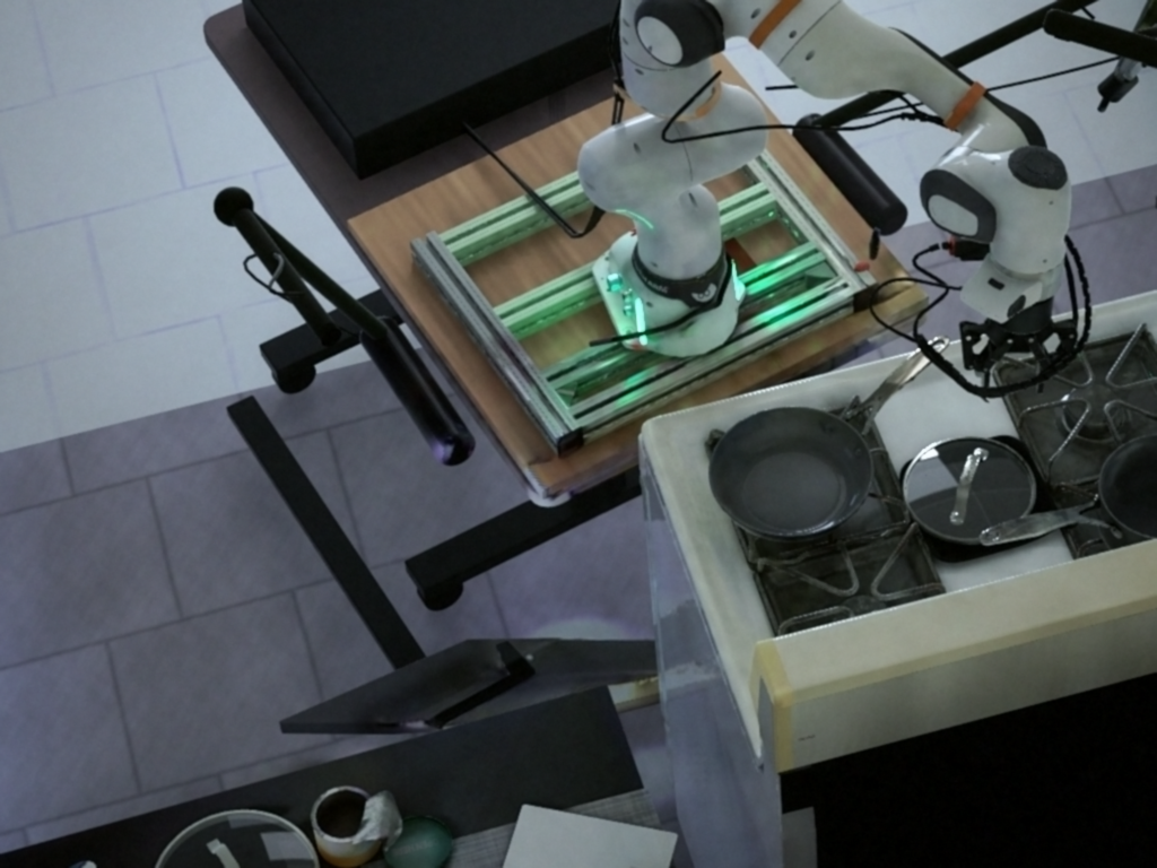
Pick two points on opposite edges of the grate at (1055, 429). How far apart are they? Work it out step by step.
Actual size ≈ 9.2 cm
Endpoints: (1024, 444), (1090, 414)
Size in pixels = √((1090 - 1024)² + (444 - 414)²) = 72 px
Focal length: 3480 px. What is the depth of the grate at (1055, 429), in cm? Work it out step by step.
Depth = focal length · actual size / size in pixels = 3480 · 9.2 / 72 = 444.7 cm
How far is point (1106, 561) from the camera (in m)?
4.02
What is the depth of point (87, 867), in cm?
432.2
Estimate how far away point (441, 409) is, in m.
4.71
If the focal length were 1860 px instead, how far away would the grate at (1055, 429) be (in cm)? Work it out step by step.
Depth = focal length · actual size / size in pixels = 1860 · 9.2 / 72 = 237.7 cm
